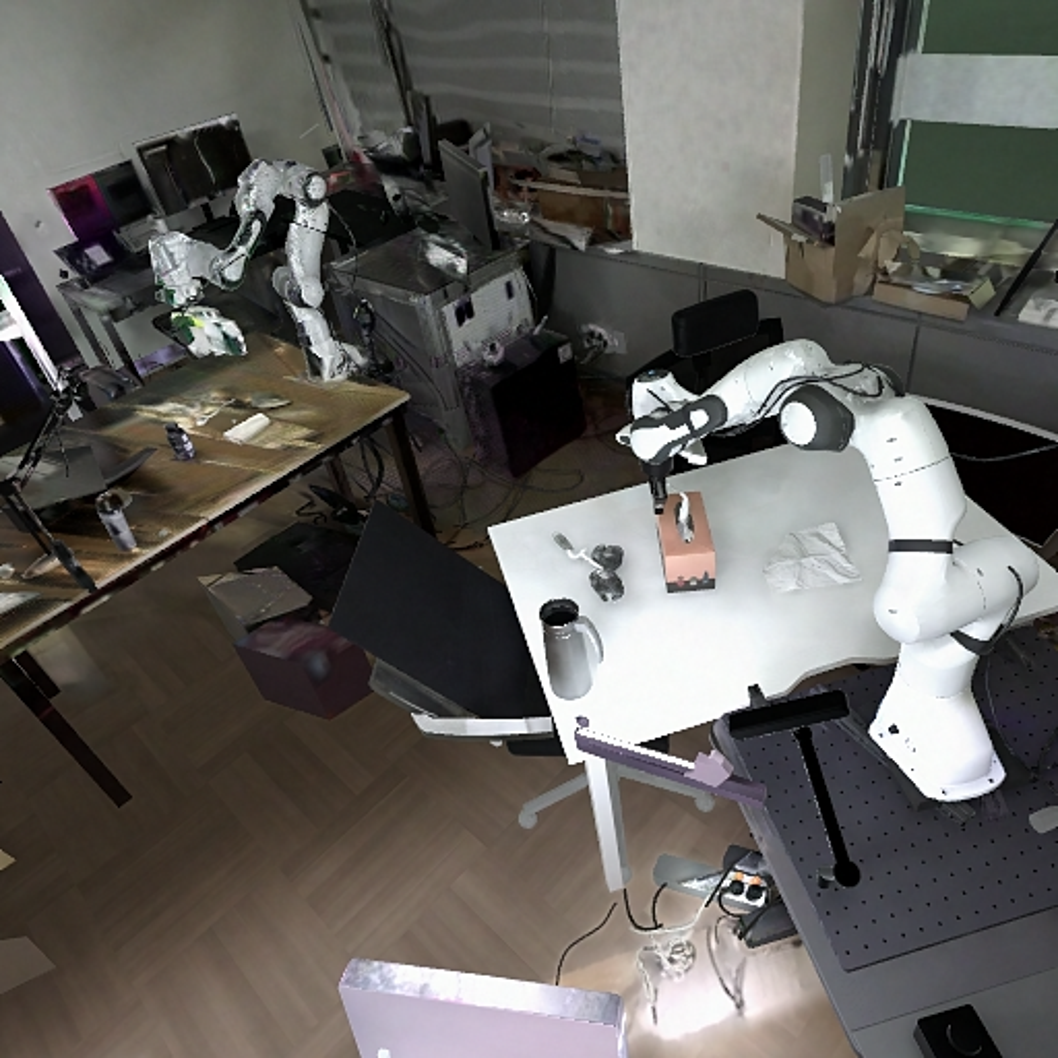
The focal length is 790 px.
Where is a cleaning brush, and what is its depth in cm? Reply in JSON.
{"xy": [602, 577], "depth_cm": 192.9}
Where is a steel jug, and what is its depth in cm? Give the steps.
Pixel: (565, 666)
Opposite edges: (545, 651), (601, 644)
Size in the image = sqrt((601 - 545)^2 + (651 - 644)^2) = 56 px
Actual size ≈ 11.7 cm
Depth = focal length * actual size / size in the image = 790 * 11.7 / 56 = 165.1 cm
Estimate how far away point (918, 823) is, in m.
1.321
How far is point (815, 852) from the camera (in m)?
1.312
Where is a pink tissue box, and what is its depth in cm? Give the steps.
Pixel: (697, 554)
Opposite edges: (659, 546), (710, 538)
Size in the image = sqrt((710 - 659)^2 + (546 - 538)^2) = 52 px
Actual size ≈ 12.9 cm
Depth = focal length * actual size / size in the image = 790 * 12.9 / 52 = 196.0 cm
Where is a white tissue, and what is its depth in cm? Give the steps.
Pixel: (821, 550)
Opposite edges: (762, 568), (847, 551)
Size in the image = sqrt((847 - 762)^2 + (568 - 551)^2) = 87 px
Actual size ≈ 21.0 cm
Depth = focal length * actual size / size in the image = 790 * 21.0 / 87 = 190.7 cm
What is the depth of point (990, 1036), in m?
1.093
